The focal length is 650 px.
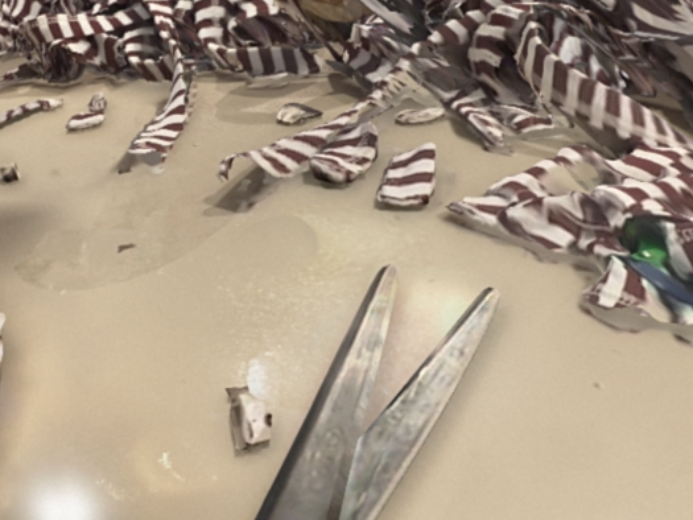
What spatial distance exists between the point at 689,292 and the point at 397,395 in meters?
0.10

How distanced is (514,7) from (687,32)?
9.3 cm

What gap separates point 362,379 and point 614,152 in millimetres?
151

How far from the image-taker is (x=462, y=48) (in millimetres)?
282

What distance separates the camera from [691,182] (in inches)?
7.46

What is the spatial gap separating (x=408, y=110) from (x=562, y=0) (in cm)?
9.1

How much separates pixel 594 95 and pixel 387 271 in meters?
0.12

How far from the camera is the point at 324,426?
0.463ft

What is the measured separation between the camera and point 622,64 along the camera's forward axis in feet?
0.91

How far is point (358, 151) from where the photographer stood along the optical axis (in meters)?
0.24

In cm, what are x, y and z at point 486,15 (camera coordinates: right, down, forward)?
(6.5, -10.9, 27.6)

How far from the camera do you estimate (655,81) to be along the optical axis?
0.28 metres

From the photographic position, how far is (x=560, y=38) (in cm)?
29.5

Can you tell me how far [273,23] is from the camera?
1.133ft

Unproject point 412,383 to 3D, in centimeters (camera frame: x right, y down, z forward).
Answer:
(1.6, 2.9, 15.3)

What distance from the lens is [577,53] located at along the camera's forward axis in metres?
0.29

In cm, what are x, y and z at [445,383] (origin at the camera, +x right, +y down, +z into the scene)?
(2.4, 2.9, 15.2)

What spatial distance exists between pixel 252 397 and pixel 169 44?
0.22 m
